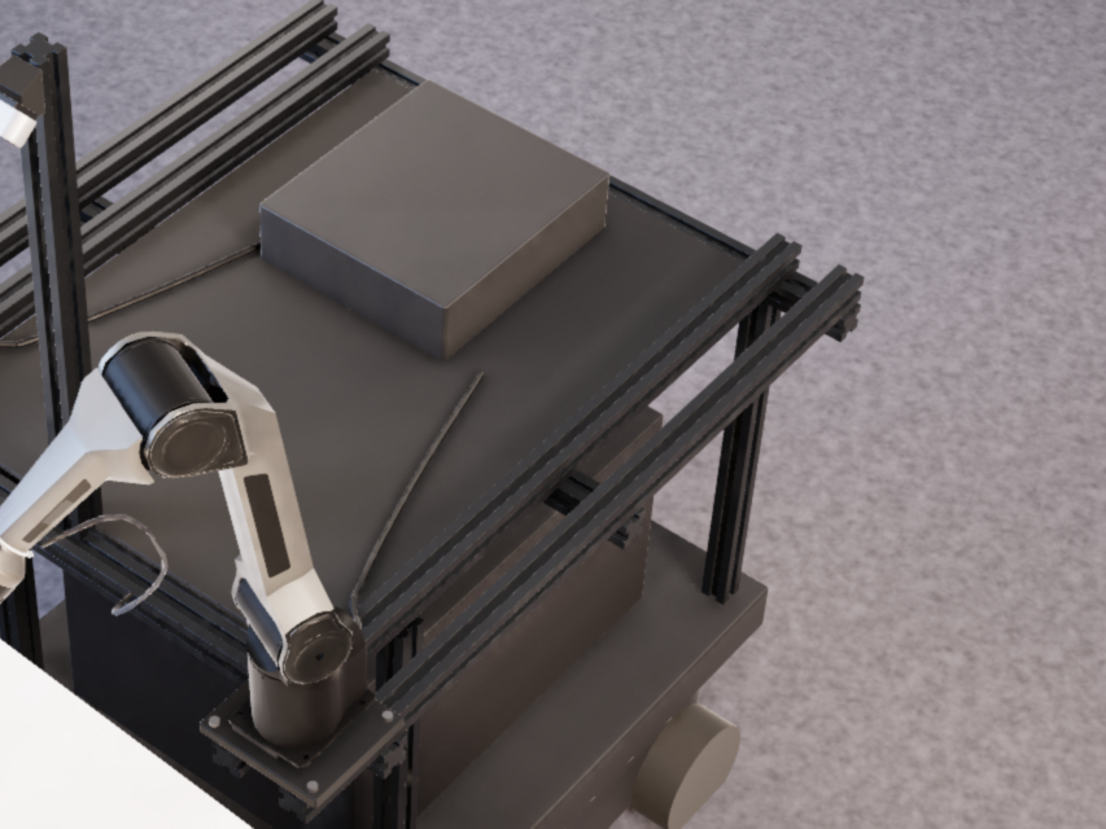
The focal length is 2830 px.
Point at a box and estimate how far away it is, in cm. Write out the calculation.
Position in the image: (484, 216)
Edges: (326, 154), (544, 277)
Span in pixels = √((544 - 326)² + (277 - 154)²) = 250 px
Physical span ≈ 24.6 cm
Distance from the camera = focal length · physical span / span in pixels = 2830 · 24.6 / 250 = 278.5 cm
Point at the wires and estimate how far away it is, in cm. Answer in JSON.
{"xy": [219, 263], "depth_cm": 273.8}
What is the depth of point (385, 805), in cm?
264.6
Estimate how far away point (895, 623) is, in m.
3.40
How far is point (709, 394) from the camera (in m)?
2.61
